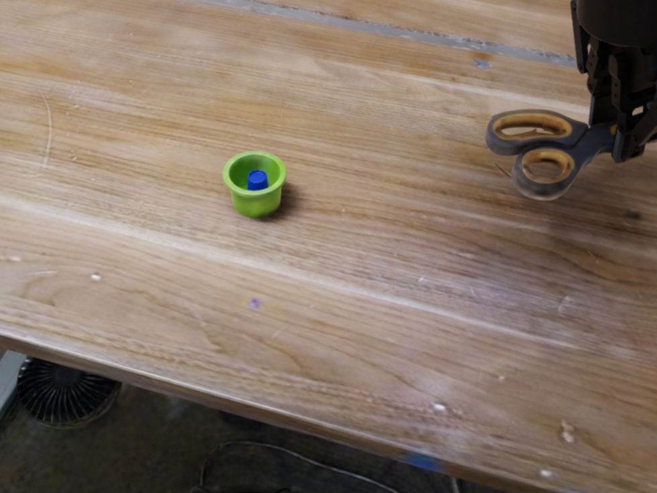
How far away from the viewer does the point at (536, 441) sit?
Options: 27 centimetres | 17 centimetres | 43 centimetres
43 centimetres
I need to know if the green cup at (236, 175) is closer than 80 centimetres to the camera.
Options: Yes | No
Yes
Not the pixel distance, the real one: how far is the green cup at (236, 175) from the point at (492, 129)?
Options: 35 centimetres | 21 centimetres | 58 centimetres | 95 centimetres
21 centimetres
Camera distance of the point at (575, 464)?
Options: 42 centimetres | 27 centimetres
42 centimetres
